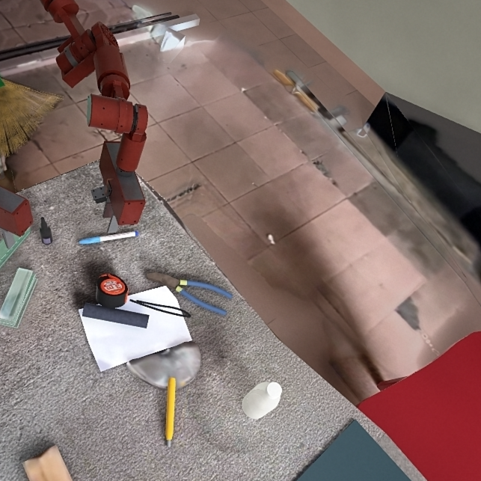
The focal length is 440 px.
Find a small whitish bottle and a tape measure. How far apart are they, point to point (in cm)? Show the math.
Small whitish bottle: at (257, 408), depth ≈ 89.8 cm
Tape measure: at (118, 292), depth ≈ 96.1 cm
Difference in the image plane ≈ 37.9 cm
Depth difference = 96.1 − 89.8 = 6.3 cm
Straight-line distance = √(difference in the image plane² + depth difference²) = √(37.9² + 6.3²) = 38.4 cm
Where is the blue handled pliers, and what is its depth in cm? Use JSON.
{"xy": [161, 278], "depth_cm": 105.7}
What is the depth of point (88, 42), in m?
0.90
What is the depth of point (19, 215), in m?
0.82
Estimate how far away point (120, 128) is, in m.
0.77
